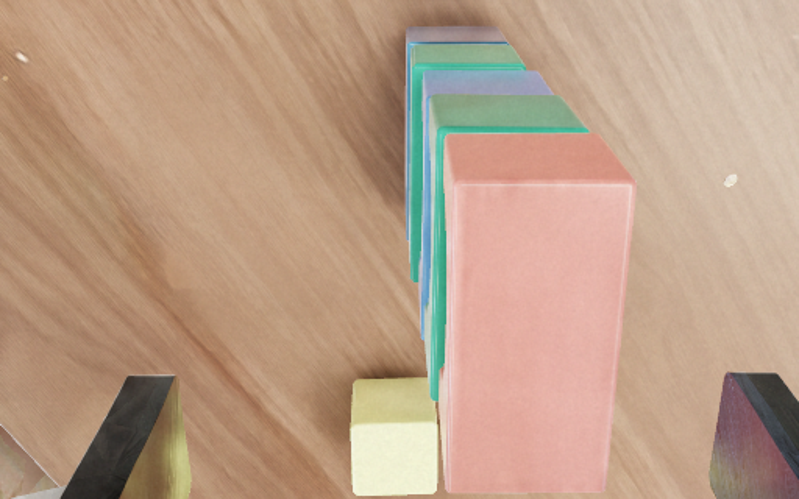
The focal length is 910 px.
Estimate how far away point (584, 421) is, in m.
0.159
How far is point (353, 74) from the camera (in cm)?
28.2
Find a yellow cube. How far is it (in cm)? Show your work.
Pixel: (403, 456)
Opposite edges: (394, 379), (394, 494)
Span in the image = 494 - 379 = 115 px
Real span ≈ 3.9 cm
Distance = focal length · real span / span in the image = 910 · 3.9 / 115 = 30.9 cm
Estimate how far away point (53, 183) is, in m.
0.295
